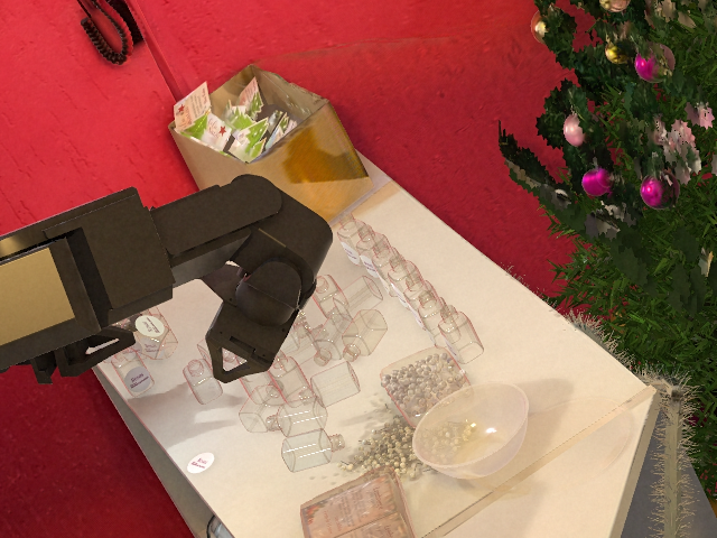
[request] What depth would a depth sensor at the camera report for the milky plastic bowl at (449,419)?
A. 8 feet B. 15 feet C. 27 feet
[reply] A
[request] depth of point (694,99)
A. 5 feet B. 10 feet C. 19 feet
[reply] B
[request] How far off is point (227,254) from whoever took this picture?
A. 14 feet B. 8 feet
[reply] B
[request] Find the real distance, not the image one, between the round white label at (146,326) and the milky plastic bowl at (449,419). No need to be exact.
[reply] 1 foot.
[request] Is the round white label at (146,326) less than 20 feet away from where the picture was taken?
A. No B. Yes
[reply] B
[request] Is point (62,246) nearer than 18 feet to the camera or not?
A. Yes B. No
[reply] A
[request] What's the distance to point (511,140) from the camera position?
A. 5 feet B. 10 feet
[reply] B
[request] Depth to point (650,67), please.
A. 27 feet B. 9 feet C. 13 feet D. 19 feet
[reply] B
